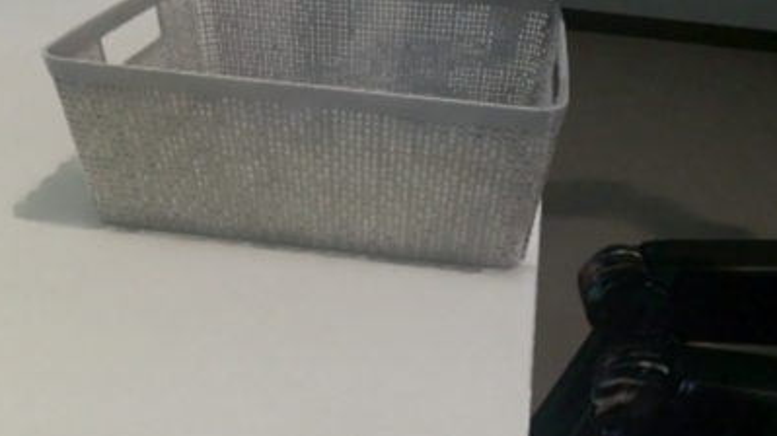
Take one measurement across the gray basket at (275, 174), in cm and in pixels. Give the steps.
Actual size ≈ 32.3 cm
Opposite edges: (54, 83), (556, 136)
Size in pixels = sqrt((556 - 54)^2 + (136 - 83)^2) = 505 px
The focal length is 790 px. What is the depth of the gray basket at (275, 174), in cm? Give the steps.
Depth = focal length * actual size / size in pixels = 790 * 32.3 / 505 = 50.5 cm
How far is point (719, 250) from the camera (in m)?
1.023
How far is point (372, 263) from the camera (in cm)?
55.8
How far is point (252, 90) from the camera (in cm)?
49.3
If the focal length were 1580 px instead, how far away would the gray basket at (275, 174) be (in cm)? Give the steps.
Depth = focal length * actual size / size in pixels = 1580 * 32.3 / 505 = 101.1 cm
